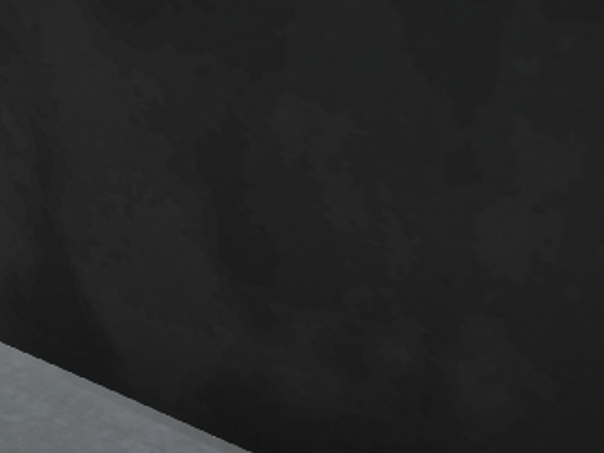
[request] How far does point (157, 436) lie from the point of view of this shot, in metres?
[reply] Estimated at 0.314 metres.
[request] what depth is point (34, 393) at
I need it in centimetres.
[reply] Approximately 33.2 centimetres.
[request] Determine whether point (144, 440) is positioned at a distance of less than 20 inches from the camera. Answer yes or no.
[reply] yes
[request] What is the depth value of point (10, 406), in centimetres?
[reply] Around 32.4 centimetres.
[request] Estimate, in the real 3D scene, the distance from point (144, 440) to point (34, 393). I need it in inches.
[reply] 1.9 inches
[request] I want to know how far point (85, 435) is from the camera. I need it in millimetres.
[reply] About 313 millimetres.
